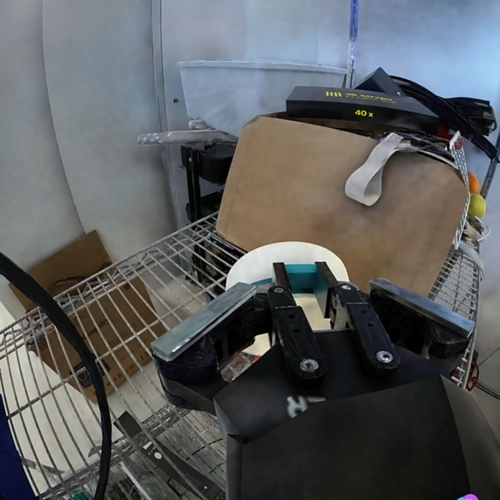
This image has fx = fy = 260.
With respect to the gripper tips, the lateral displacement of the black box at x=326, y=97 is 0.089 m to the right.
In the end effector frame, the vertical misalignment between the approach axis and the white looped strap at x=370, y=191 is 0.045 m up.
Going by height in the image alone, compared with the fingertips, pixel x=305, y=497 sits lower.
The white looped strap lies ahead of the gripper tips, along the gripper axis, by 0.155 m.
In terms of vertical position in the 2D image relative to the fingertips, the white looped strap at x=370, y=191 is further up.
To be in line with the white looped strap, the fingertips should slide 0.119 m to the right.
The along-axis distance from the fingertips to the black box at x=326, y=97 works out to 0.271 m.
